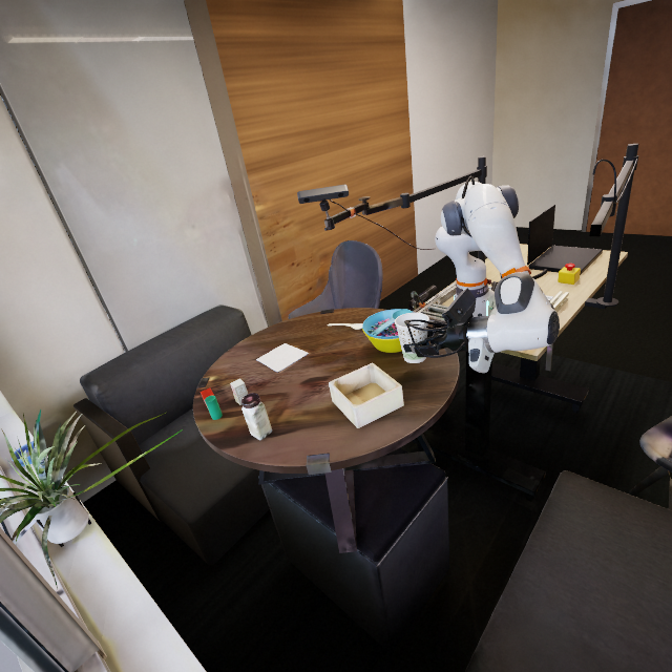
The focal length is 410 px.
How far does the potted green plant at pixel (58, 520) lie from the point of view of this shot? 0.99 m
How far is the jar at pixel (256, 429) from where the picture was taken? 0.95 m
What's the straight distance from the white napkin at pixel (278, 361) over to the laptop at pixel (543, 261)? 1.52 m
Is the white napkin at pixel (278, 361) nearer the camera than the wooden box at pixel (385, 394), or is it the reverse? The wooden box
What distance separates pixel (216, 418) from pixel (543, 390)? 1.96 m
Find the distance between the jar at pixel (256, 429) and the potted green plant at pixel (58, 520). 0.54 m
